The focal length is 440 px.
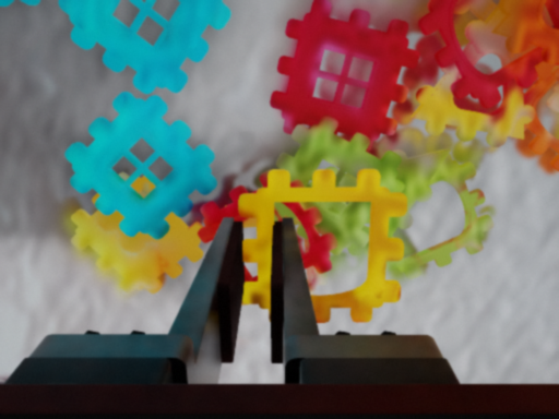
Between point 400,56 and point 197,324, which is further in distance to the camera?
point 400,56

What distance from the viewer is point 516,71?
17.2cm

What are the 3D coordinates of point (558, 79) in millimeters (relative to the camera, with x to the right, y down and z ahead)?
(112, -52, 177)

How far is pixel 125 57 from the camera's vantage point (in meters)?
0.18

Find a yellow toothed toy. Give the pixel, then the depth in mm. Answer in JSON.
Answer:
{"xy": [502, 127], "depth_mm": 184}

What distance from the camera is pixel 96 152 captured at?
0.19m

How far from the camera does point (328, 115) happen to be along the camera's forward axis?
0.18 m

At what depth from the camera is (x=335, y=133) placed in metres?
0.19

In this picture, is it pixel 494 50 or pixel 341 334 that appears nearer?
pixel 341 334

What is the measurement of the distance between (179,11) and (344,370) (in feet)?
0.49

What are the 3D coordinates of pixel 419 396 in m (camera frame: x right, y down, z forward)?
(0.019, 0.025, 0.059)

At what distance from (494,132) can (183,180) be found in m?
0.13

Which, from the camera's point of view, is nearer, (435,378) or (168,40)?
(435,378)

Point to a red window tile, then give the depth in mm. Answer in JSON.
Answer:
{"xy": [301, 88], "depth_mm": 182}

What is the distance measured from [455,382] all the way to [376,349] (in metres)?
0.01

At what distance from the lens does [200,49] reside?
0.17 meters

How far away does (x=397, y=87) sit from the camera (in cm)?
18.2

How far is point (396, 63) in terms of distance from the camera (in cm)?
17.8

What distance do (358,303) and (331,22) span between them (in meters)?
0.11

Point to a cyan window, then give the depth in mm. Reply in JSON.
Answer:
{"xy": [169, 57], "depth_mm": 177}
